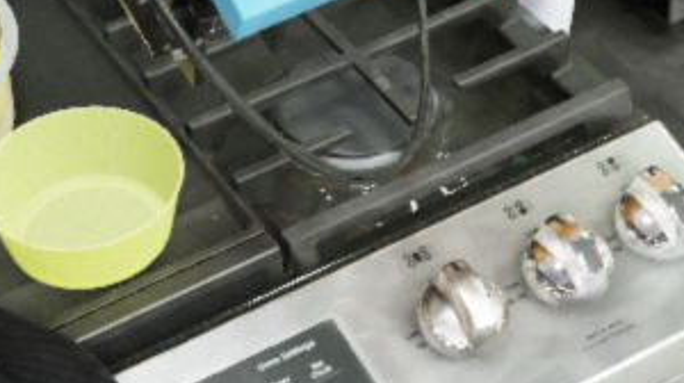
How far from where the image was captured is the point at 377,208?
1121mm

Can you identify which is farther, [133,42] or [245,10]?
[133,42]

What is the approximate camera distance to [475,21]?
129.5cm

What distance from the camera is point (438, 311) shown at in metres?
1.086

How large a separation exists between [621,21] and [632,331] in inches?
13.79

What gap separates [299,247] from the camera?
110.5cm

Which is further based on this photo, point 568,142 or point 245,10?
point 568,142

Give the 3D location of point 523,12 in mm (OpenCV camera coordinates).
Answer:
(121, -120, 1281)

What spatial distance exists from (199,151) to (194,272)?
0.102 m

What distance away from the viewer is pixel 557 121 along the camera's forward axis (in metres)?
1.166

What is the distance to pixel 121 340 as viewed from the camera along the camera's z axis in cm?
107.0

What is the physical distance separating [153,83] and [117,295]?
19.2 cm

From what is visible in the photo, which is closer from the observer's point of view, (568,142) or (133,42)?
(568,142)

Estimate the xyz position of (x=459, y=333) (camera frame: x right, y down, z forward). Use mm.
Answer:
(67, 81, 1080)

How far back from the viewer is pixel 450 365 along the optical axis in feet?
3.567

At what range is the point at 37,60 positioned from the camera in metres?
1.241

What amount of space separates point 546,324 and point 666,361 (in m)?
0.076
